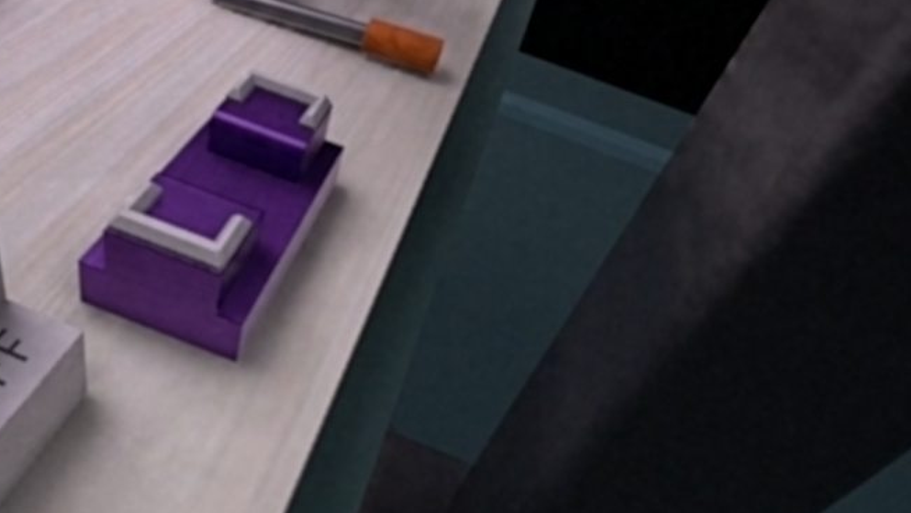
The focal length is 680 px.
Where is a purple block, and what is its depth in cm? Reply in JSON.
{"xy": [217, 273], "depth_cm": 17.7}
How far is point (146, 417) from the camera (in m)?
0.180
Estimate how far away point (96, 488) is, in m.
0.163
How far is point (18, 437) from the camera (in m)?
0.152
